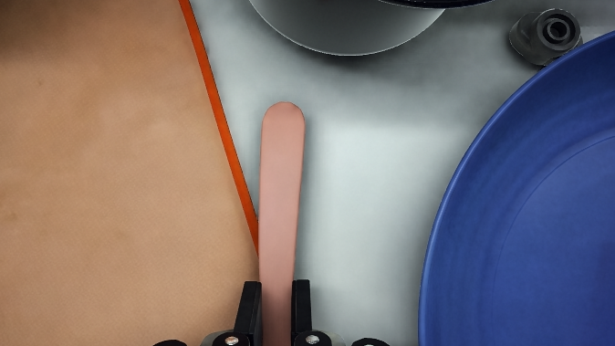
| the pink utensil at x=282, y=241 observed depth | 19.5 centimeters |
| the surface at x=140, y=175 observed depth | 21.3 centimeters |
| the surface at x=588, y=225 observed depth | 21.1 centimeters |
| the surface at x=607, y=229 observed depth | 21.1 centimeters |
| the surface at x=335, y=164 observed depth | 21.7 centimeters |
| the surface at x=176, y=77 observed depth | 21.9 centimeters |
